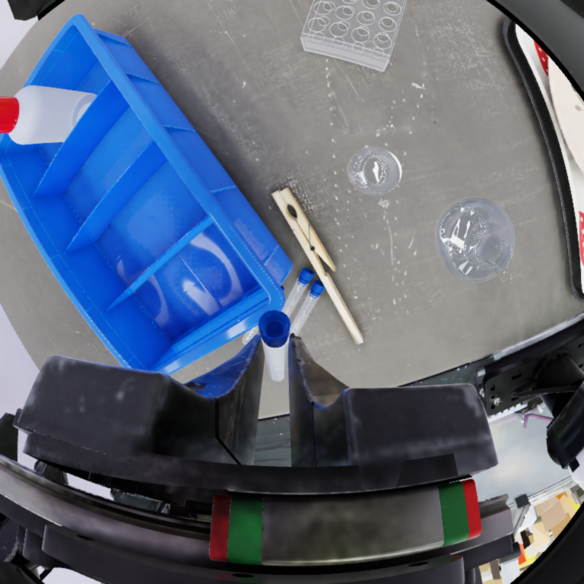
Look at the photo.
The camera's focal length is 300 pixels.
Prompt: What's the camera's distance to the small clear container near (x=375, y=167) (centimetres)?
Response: 24.8 centimetres

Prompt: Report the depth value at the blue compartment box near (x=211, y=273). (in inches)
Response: 12.2 inches

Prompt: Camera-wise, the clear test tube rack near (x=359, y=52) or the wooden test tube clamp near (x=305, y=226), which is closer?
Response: The clear test tube rack

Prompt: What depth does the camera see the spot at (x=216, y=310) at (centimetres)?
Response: 32.8 centimetres

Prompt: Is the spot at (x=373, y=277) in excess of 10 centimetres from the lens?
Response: Yes

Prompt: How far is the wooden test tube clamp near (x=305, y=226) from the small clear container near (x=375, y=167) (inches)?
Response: 3.3 inches

